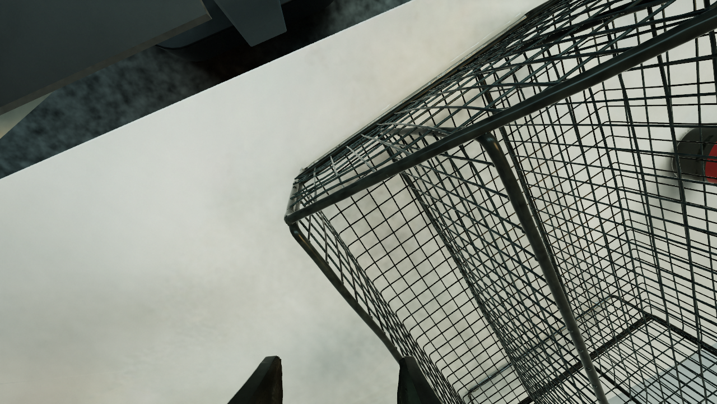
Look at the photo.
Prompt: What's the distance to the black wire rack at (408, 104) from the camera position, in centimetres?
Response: ~17.1 cm

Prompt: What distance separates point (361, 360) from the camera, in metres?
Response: ~0.289 m

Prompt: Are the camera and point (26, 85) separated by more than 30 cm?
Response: No

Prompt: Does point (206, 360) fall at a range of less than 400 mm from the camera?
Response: Yes

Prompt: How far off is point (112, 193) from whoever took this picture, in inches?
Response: ~7.7 in

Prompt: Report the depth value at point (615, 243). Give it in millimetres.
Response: ~307 mm

